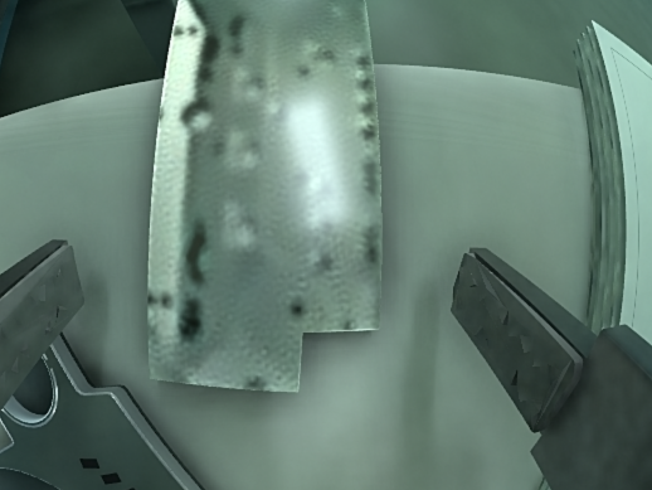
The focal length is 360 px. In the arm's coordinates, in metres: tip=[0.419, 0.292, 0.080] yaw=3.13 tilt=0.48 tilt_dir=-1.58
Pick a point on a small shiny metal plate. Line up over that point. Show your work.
Small shiny metal plate: pixel (286, 208)
Going straight down, the gripper lands at: (267, 281)
Error right in the picture ≈ 0.004 m
Error up in the picture ≈ 0.018 m
Picture right, in the arm's axes = (cos(yaw), sin(yaw)) = (cos(3.13), sin(3.13)) = (-1.000, 0.012)
Picture up, in the arm's axes = (-sin(yaw), cos(yaw)) = (-0.012, -1.000)
Move = error right · picture right + error up · picture up = 0.004 · (-1.000, 0.012) + 0.018 · (-0.012, -1.000) = (-0.004, -0.018) m
Target = tip + move = (0.419, 0.292) + (-0.004, -0.018) = (0.415, 0.274) m
Distance to move = √((-0.004)² + (-0.018)²) = 0.018 m
Lined up before the move (within 0.02 m)? 0.018 < 0.02, so yes
